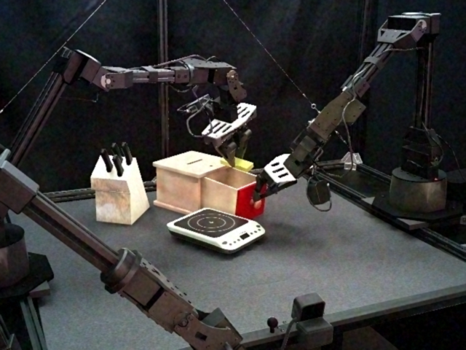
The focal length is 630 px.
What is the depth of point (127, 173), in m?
1.390
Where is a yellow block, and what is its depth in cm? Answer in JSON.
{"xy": [242, 162], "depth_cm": 145.0}
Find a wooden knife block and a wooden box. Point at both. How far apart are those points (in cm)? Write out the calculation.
Wooden knife block: pixel (124, 192), depth ≈ 140.8 cm
Wooden box: pixel (171, 193), depth ≈ 152.0 cm
Difference in the image plane ≈ 9.4 cm
Depth difference = 152.0 − 140.8 = 11.2 cm
Distance = √(difference in the image plane² + depth difference²) = √(9.4² + 11.2²) = 14.6 cm
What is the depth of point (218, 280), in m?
1.178
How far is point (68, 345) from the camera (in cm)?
96.0
